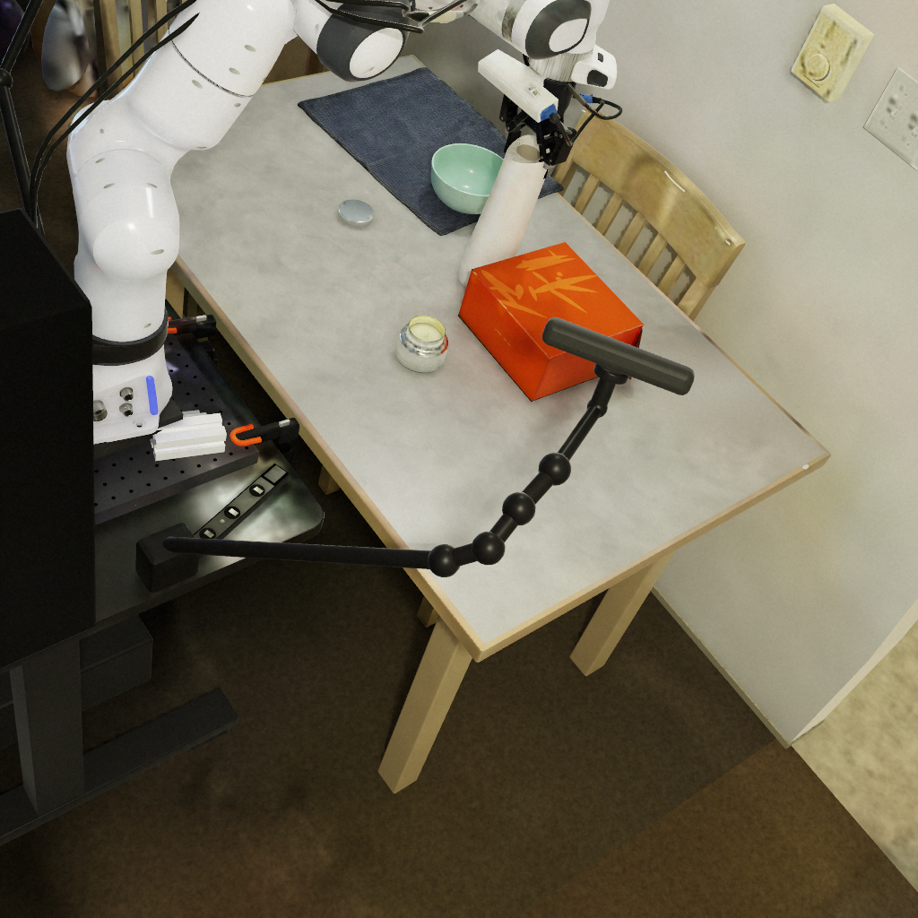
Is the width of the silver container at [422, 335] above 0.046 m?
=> Yes.
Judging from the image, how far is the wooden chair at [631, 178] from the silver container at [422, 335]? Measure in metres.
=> 0.61 m.
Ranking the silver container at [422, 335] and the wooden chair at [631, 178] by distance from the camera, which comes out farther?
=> The wooden chair.
